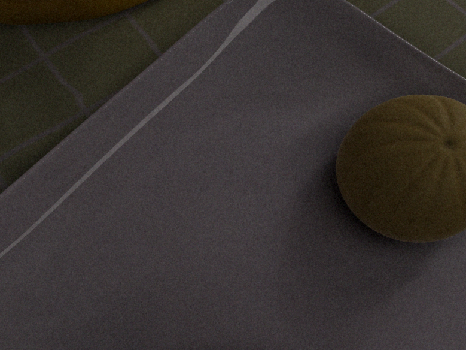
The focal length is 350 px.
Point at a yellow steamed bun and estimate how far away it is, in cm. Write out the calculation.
Pixel: (389, 151)
Endpoints: (418, 94), (418, 242)
Size in the image = 242 - 94 = 148 px
True size ≈ 5.1 cm
Depth = focal length · true size / size in the image = 350 · 5.1 / 148 = 12.1 cm
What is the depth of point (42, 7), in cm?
16.9
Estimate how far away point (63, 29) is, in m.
0.176
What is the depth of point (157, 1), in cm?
18.5
